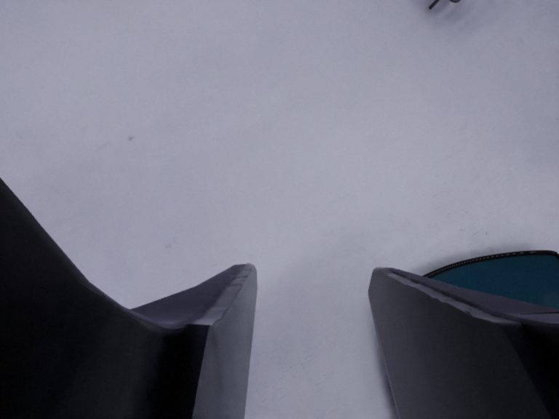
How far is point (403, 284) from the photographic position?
9.5 centimetres

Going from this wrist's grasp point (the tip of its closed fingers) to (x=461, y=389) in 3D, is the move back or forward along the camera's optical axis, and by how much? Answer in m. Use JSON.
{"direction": "back", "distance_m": 0.051}

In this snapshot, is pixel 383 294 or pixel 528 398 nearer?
pixel 528 398

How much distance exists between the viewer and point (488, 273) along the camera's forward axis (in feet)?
1.178

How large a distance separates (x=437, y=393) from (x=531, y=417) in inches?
1.15

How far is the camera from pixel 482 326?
0.202 feet

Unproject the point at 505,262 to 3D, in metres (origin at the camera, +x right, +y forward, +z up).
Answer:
(0.190, 0.360, -0.044)

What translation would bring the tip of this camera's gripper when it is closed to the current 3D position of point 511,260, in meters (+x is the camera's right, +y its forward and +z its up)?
(0.185, 0.240, -0.028)

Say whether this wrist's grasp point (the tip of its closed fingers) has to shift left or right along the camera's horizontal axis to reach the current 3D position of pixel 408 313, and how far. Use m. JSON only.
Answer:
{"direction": "right", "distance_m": 0.018}

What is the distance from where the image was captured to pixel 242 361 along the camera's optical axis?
91 millimetres

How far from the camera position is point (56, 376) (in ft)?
0.074

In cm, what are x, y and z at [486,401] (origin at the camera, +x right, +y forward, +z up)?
(3.0, 6.2, -2.7)

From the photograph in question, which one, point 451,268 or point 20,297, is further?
point 451,268

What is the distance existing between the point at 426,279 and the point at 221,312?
0.053m

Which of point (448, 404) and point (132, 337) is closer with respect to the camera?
point (132, 337)

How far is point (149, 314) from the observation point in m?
0.060

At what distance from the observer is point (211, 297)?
0.073m

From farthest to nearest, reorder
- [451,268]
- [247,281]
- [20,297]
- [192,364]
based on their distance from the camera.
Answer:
[451,268]
[247,281]
[192,364]
[20,297]

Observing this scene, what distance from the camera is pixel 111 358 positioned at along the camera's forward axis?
0.030 meters

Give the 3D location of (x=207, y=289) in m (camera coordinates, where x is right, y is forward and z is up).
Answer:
(-0.013, 0.081, -0.015)

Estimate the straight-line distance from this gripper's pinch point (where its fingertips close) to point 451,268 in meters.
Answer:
0.265

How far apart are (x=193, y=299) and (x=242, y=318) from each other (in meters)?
0.019

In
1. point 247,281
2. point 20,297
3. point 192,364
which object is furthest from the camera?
point 247,281

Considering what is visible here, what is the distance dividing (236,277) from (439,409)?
48mm

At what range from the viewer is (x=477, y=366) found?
0.209 feet

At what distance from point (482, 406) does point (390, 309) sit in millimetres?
44

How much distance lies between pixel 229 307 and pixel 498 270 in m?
0.351
